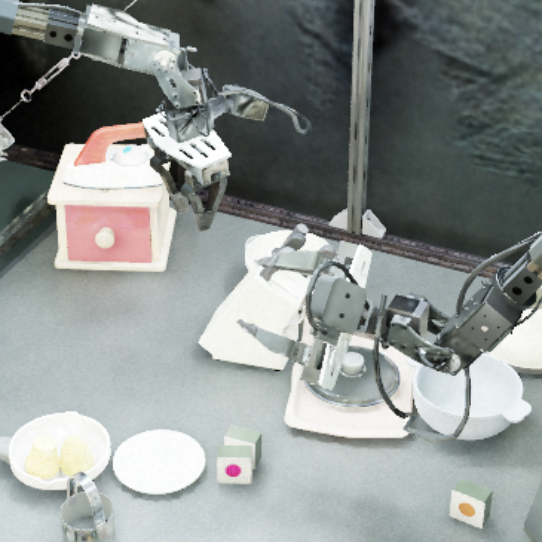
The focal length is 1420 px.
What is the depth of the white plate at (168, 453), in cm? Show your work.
Actual size ≈ 10.1 cm
Edge pixels: (112, 462), (204, 462)
Apparent size = 204 - 112 = 92 px
Depth = focal length · actual size / apparent size = 1420 · 10.1 / 92 = 155.9 cm
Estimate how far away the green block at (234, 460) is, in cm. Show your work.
Actual size ≈ 4.3 cm
Edge pixels: (234, 445), (234, 484)
Apparent size = 484 - 445 = 39 px
Depth = focal length · actual size / apparent size = 1420 · 4.3 / 39 = 156.6 cm
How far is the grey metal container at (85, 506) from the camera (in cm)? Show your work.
Actual size ≈ 5.5 cm
Edge pixels: (61, 506), (114, 506)
Apparent size = 114 - 61 = 53 px
Depth = focal length · actual size / apparent size = 1420 · 5.5 / 53 = 147.4 cm
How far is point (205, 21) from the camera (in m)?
1.914
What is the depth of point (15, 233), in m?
1.957
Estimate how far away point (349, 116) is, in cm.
188.4
